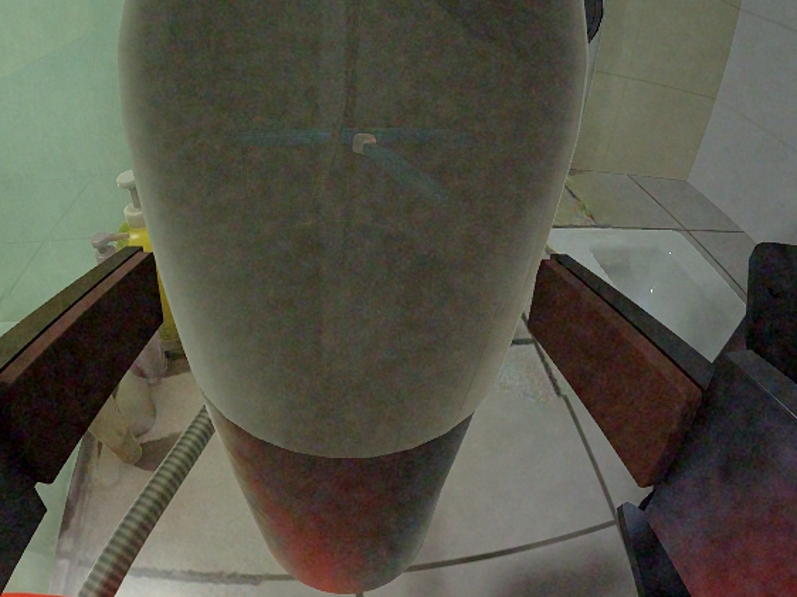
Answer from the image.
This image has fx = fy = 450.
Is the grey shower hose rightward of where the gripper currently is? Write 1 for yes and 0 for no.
0

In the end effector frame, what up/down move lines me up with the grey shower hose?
Down: 10.8 centimeters

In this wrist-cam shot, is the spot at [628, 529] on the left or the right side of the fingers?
Right

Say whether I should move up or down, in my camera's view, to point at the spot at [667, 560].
Down

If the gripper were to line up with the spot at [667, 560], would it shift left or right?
Right

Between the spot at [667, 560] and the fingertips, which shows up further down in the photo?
The spot at [667, 560]

